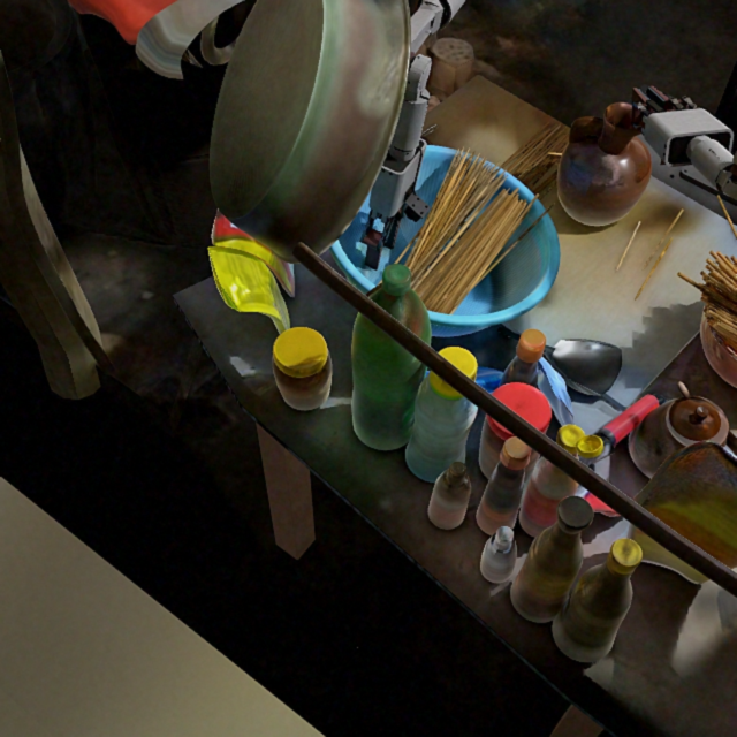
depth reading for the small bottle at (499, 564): 4.1 ft.
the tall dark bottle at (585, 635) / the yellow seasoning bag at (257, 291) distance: 2.1 ft.
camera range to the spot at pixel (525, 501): 4.2 ft.
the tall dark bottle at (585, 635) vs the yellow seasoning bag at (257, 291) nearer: The tall dark bottle.
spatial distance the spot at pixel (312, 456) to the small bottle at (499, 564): 1.0 ft.
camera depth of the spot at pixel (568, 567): 3.7 ft.
